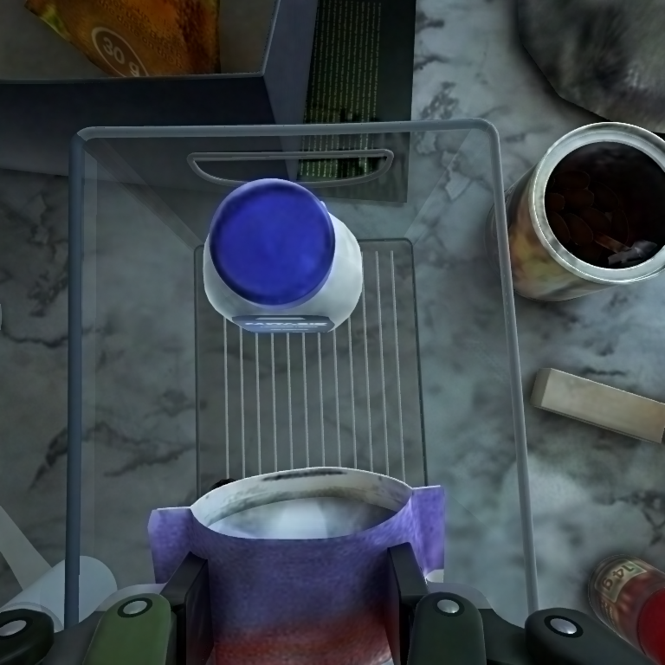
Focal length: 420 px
the wooden block seen at x=643, y=416 z distance from camera: 25.1 cm
estimated depth of the spot at pixel x=13, y=182: 27.0 cm
the spot at pixel x=313, y=316 depth value: 15.4 cm
the spot at pixel x=458, y=88 distance to camera: 28.3 cm
the spot at pixel x=606, y=188 z distance from camera: 25.4 cm
front-most of the spot at pixel x=274, y=164, the spot at pixel x=349, y=101: The spot at pixel x=274, y=164
Euclidean the wooden block seen at x=643, y=416–the spot at pixel x=310, y=517: 23.5 cm
the spot at pixel x=349, y=101–the spot at pixel x=606, y=188 distance: 17.1 cm
